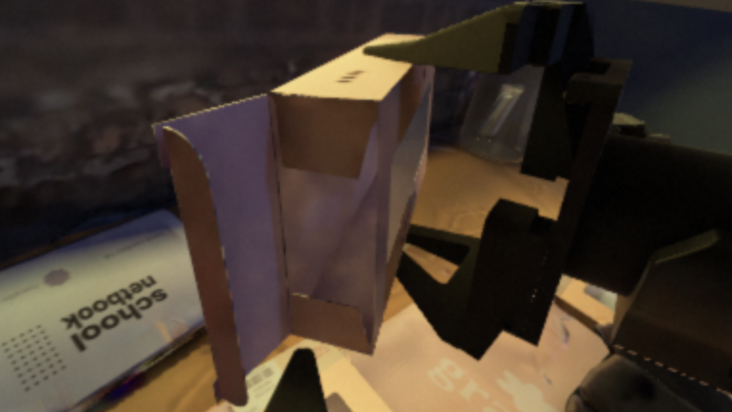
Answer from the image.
What distance lies between the folded black garment near (635, 386) and the tips of the gripper (centimeters)? Answer: 43.9
In your own frame, how far and which ways do you need to move to touch pixel (228, 169) (centimeters)? Count right and up and forward as positive. Answer: -2.1, +4.9, +2.2
Within 1 cm, is the end effector aimed at the beige window box near (351, 207)? Answer: No
Should the end effector go left or right so it's aligned with pixel (470, 359)? Answer: right
